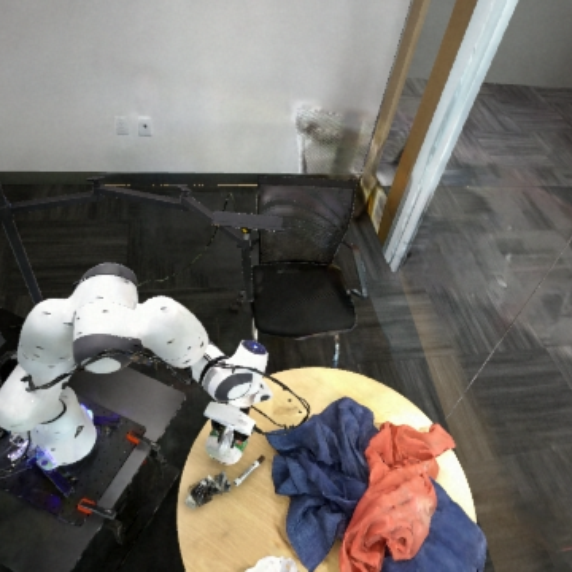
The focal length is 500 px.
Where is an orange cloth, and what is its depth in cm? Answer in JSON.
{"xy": [401, 496], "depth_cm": 142.1}
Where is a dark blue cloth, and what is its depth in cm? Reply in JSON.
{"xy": [328, 491], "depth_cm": 147.4}
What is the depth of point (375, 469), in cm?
147.8
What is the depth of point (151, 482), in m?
2.156
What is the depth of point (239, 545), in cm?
139.2
